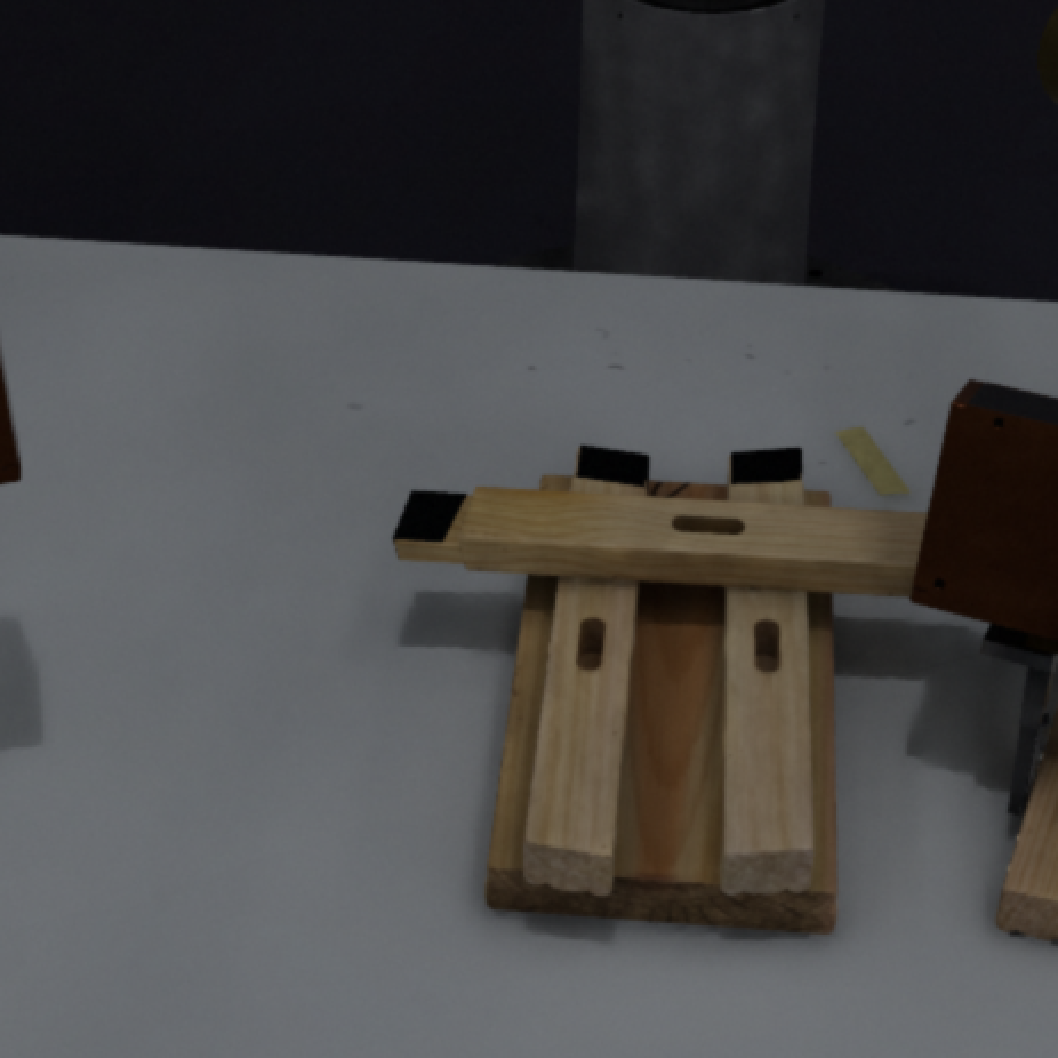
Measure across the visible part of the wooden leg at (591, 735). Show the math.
True size: about 3.4 cm
Endpoints: (539, 731), (626, 738)
Size in pixels = sqrt((626 - 539)^2 + (738 - 731)^2) = 87 px
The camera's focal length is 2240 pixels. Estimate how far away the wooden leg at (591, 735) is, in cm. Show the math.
Distance = focal length * true size / size in pixels = 2240 * 3.4 / 87 = 87.5 cm
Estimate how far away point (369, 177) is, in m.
2.664
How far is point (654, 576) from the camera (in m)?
0.940
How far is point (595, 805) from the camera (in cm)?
85.0
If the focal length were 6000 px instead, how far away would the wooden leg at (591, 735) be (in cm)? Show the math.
Distance = focal length * true size / size in pixels = 6000 * 3.4 / 87 = 234.5 cm
